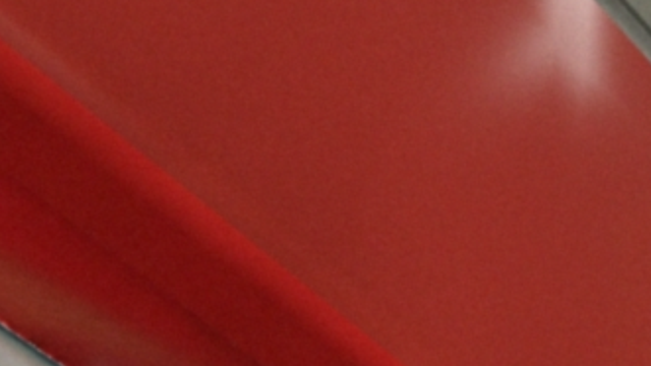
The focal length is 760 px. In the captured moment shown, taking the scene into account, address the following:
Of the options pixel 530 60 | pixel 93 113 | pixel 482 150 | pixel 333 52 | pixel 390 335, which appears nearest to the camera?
pixel 93 113

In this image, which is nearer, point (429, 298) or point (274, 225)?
point (274, 225)

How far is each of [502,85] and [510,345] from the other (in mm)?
96

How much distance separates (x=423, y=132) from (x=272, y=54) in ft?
0.161

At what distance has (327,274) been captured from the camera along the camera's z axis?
0.502ft

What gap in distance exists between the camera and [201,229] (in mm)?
145

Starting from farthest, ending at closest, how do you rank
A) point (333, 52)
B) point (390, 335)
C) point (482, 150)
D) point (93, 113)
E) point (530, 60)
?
1. point (530, 60)
2. point (482, 150)
3. point (333, 52)
4. point (390, 335)
5. point (93, 113)

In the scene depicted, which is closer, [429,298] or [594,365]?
[429,298]

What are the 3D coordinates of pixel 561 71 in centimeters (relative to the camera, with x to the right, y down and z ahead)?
(9.1, -4.3, 28.5)

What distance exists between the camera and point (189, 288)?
15.7 cm

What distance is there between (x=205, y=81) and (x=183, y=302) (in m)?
0.045

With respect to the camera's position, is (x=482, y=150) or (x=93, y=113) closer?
(x=93, y=113)

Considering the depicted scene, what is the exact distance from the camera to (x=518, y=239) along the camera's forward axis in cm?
20.6

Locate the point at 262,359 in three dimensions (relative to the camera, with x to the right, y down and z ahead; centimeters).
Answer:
(-1.3, 3.7, 16.6)

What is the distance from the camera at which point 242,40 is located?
169 mm

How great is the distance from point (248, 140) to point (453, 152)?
71 millimetres

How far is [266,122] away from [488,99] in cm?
9.7

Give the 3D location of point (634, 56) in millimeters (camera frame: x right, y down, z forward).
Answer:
(151, -62, 357)

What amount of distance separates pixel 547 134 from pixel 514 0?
6.7cm

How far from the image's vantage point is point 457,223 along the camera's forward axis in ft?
0.624

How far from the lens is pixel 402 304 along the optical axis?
6.41 inches

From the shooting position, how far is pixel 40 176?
14.8 centimetres

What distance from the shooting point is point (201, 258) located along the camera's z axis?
150mm
